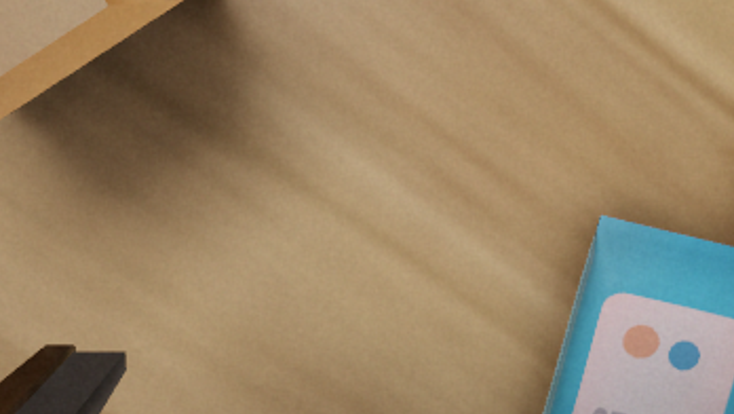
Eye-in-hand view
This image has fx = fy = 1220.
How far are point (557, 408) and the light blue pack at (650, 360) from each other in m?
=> 0.029 m
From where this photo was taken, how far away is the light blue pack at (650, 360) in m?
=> 0.332 m
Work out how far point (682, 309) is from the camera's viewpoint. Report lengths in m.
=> 0.329 m
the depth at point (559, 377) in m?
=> 0.340 m
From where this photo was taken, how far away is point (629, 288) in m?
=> 0.328 m
